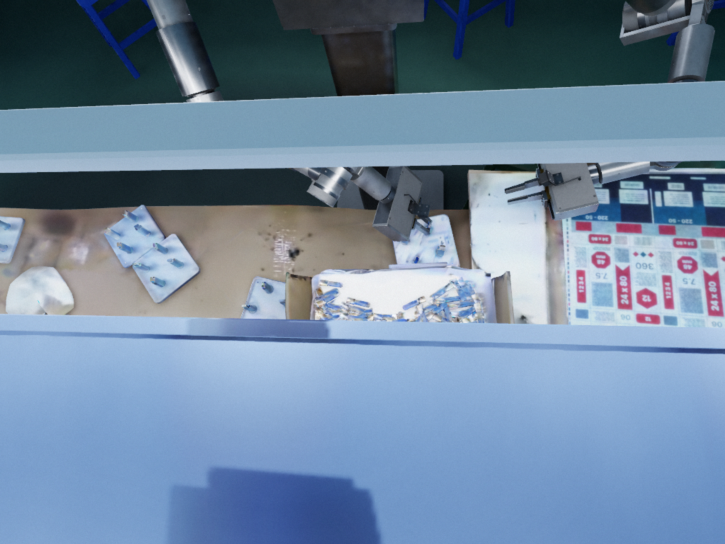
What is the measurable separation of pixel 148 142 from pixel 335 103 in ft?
0.557

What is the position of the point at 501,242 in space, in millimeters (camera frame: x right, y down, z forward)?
(341, -72, 1014)

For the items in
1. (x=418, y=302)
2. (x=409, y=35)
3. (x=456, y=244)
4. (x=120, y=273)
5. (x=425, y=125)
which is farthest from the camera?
(x=409, y=35)

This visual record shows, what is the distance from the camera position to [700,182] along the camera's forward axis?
98.8 centimetres

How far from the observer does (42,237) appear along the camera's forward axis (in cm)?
122.0

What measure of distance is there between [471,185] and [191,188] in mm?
1540

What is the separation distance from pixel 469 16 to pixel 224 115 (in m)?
2.005

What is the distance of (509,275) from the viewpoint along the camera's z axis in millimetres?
751

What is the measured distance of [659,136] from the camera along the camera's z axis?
0.309 metres

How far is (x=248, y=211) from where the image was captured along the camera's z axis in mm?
1159

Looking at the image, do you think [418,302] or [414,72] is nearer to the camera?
[418,302]

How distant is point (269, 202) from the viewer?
2006 millimetres

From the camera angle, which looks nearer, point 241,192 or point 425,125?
point 425,125

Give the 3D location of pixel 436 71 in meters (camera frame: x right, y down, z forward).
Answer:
(0.375, -1.018, 2.098)

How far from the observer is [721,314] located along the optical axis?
2.959ft

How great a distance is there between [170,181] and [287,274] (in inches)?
62.65

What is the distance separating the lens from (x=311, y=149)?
34.5 cm
